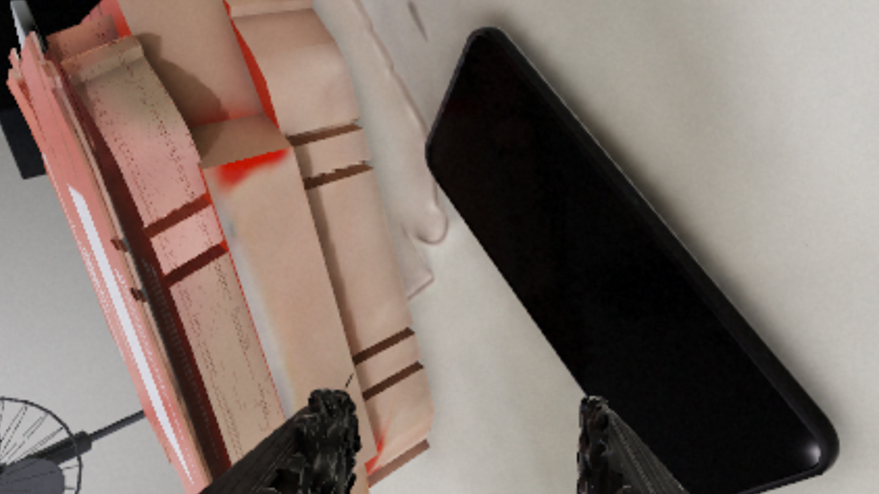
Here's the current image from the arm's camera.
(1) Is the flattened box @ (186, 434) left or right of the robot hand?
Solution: Left, no doubt.
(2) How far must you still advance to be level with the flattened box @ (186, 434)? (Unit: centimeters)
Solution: 11.4 centimeters forward.
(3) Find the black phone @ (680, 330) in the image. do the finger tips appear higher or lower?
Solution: The finger tips are lower in the image.
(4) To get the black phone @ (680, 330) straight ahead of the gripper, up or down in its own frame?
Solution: Move the gripper down.
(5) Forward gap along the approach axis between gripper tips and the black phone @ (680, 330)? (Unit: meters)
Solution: I'd say 0.078 meters.
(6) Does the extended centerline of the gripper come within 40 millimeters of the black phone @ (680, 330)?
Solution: no
